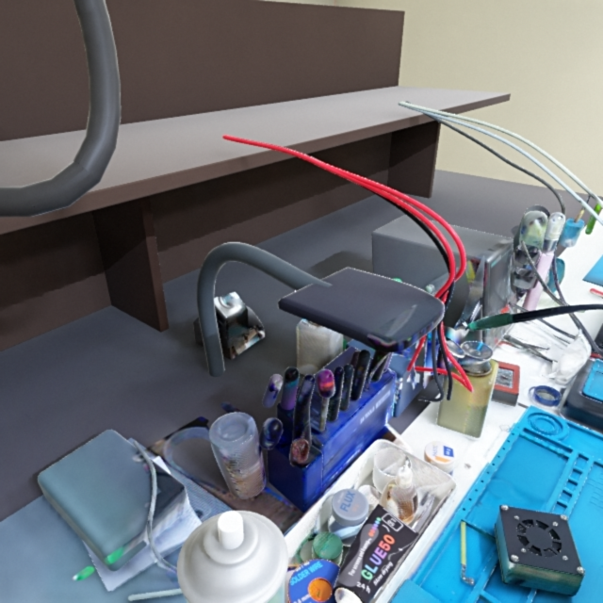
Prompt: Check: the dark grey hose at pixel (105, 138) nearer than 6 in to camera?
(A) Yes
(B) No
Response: (B)

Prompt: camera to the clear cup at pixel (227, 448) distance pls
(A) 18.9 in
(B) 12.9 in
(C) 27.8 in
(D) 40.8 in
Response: (A)

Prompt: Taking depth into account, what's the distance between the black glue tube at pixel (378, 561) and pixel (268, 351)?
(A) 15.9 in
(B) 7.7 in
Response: (A)

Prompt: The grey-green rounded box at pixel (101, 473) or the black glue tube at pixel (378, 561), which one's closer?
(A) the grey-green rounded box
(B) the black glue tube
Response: (B)

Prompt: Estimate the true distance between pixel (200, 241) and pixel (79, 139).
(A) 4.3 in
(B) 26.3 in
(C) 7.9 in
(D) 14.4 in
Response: (D)

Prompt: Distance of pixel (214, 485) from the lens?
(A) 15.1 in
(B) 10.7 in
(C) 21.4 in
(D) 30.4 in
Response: (C)

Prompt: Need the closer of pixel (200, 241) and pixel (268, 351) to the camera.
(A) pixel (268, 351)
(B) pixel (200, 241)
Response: (A)

